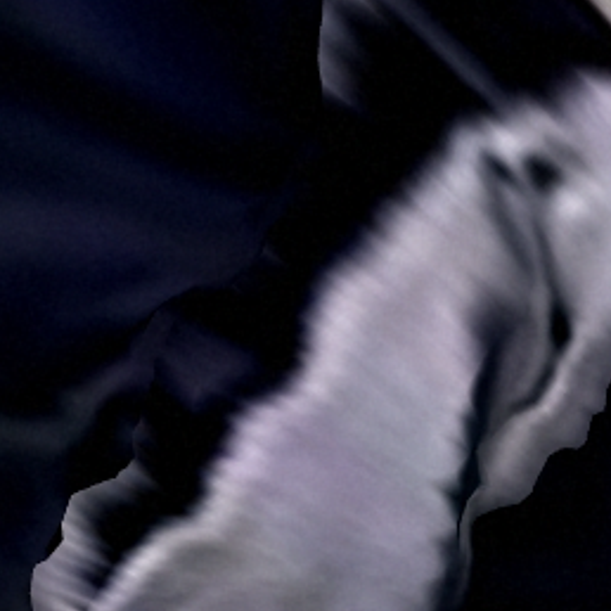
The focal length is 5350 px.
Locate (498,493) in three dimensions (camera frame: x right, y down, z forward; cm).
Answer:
(8.4, 8.2, 233.8)

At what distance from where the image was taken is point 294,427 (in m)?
2.351

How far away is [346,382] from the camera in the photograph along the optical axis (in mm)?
2346

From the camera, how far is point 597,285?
2358 millimetres

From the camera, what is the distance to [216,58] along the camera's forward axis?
2.405 meters

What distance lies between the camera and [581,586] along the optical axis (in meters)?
2.340

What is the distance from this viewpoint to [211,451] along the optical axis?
2.358m

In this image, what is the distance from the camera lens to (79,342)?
7.809ft

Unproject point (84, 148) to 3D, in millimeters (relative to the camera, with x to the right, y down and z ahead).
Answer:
(-99, -71, 2397)

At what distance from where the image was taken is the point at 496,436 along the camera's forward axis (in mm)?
2339

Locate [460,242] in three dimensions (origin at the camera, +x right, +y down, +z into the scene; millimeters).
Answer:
(69, -28, 2367)

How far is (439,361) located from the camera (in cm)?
233.7
